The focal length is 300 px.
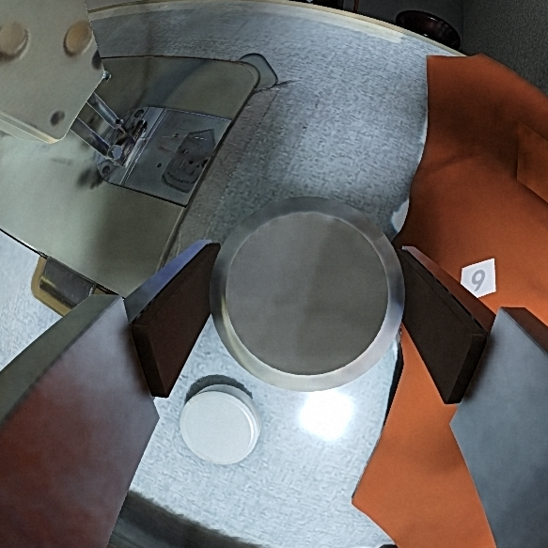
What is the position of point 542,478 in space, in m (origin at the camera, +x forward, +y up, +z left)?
(0.018, -0.023, -0.031)

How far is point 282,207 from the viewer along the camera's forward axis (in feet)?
0.231

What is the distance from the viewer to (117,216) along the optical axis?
6.71 inches

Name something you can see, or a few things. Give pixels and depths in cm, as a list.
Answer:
- sewing machine slide plate [170, 166]: 17.1 cm

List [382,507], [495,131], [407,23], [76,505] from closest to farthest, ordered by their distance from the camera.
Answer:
[76,505], [382,507], [495,131], [407,23]

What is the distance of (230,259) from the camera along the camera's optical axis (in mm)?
68

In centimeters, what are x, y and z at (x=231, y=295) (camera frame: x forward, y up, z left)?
(6.5, -0.5, 0.9)

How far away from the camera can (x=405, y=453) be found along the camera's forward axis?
12.4 centimetres

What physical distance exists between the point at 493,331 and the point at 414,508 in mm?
144

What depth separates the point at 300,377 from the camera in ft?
0.212

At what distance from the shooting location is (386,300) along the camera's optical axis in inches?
2.42

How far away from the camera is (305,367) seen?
0.205 ft

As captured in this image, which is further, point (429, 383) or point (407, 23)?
point (407, 23)

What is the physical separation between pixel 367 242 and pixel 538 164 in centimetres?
18.6

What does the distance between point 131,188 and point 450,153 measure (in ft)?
0.655

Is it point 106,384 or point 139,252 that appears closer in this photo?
point 106,384

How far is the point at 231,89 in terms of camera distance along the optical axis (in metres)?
0.176
